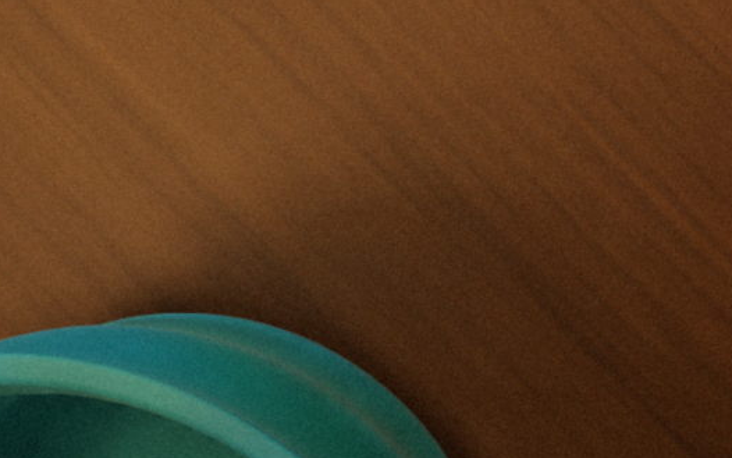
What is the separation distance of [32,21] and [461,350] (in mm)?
43

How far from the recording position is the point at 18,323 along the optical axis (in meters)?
0.173

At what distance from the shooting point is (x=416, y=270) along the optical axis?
0.164 meters

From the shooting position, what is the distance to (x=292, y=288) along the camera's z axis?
16.7 centimetres

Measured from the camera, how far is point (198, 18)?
0.164m

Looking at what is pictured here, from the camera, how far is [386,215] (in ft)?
0.538

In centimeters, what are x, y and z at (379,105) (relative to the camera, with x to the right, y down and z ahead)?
(0.1, -1.0, 16.2)

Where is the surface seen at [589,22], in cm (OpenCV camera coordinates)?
(1.7, -1.6, 15.8)

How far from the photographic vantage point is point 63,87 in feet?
0.551

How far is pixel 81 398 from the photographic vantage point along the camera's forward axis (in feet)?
0.554

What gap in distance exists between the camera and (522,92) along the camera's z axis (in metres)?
0.160

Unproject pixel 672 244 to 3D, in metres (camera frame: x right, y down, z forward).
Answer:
(0.024, 0.001, 0.159)

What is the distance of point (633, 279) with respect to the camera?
0.161 metres
